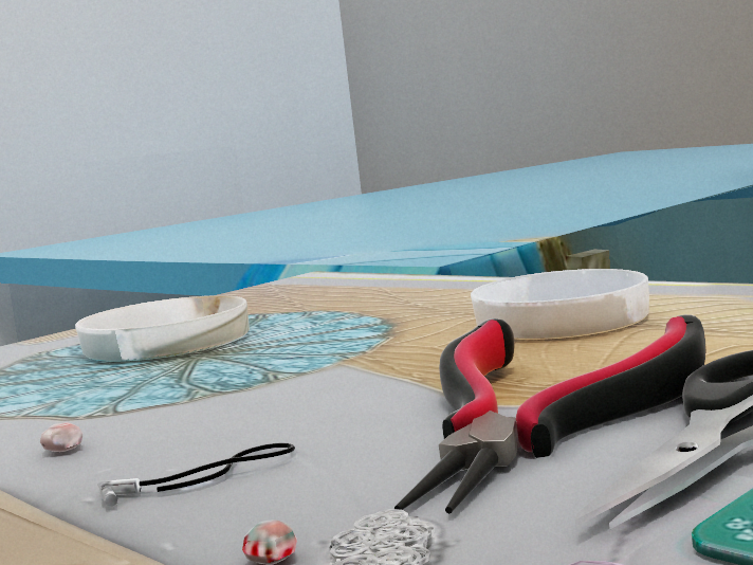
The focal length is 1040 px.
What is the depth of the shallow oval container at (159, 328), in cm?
40.7
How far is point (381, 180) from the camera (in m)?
1.48
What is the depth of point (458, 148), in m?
1.61
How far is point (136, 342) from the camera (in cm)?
40.8
